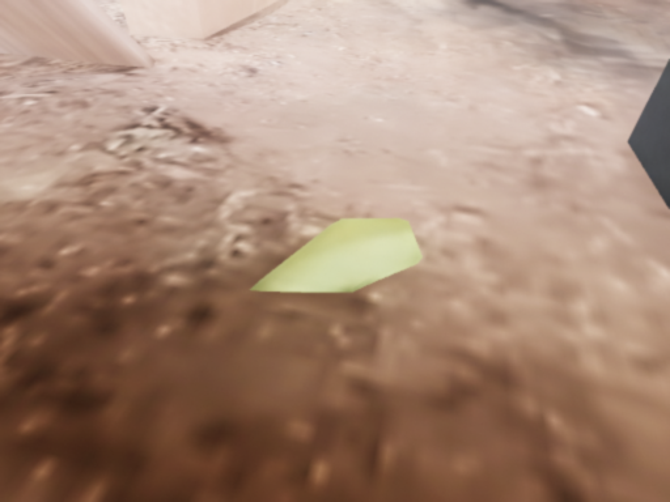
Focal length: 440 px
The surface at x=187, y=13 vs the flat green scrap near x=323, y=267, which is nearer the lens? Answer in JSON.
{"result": "flat green scrap near x=323, y=267"}

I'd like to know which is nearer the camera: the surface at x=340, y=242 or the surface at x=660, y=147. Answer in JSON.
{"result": "surface at x=340, y=242"}

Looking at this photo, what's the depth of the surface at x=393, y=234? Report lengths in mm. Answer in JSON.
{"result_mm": 207}

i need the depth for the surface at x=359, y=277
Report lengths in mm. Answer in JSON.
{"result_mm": 185}

